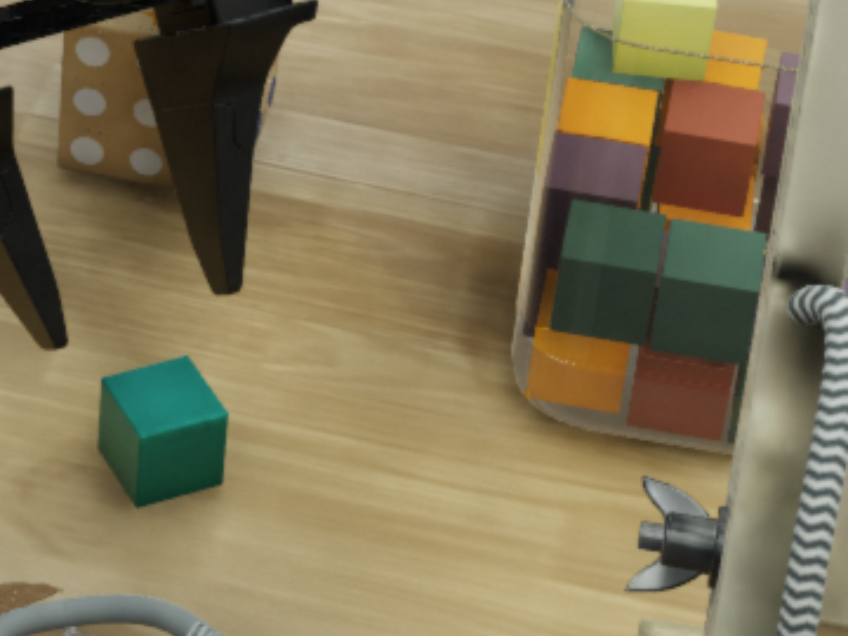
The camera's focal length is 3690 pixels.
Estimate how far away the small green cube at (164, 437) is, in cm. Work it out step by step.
True size ≈ 3.5 cm
Edges: (145, 367), (180, 496)
Size in pixels = √((180 - 145)² + (496 - 367)²) = 134 px
Depth = focal length · true size / size in pixels = 3690 · 3.5 / 134 = 96.4 cm
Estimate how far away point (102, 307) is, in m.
1.027
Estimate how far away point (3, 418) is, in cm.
98.9
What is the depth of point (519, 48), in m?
1.131
